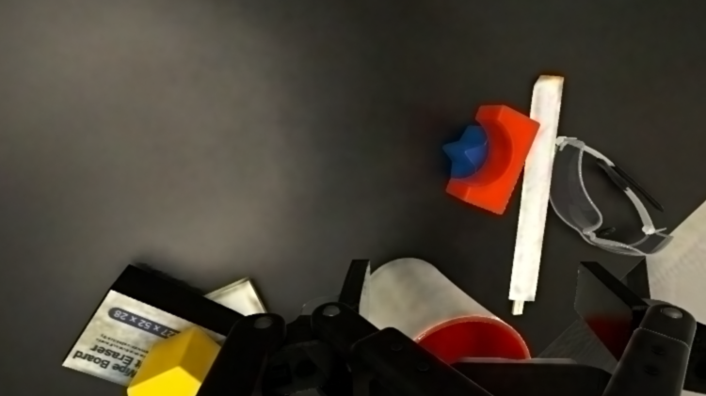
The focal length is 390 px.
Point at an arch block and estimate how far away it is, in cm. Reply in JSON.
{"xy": [496, 187], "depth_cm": 23.4}
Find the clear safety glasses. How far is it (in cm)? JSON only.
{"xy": [585, 216], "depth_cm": 30.4}
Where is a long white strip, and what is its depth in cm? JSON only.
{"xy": [539, 179], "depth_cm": 31.5}
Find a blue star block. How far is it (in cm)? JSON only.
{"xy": [473, 149], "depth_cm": 25.7}
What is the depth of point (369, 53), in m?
0.264
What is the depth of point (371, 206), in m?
0.288
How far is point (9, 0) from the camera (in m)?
0.207
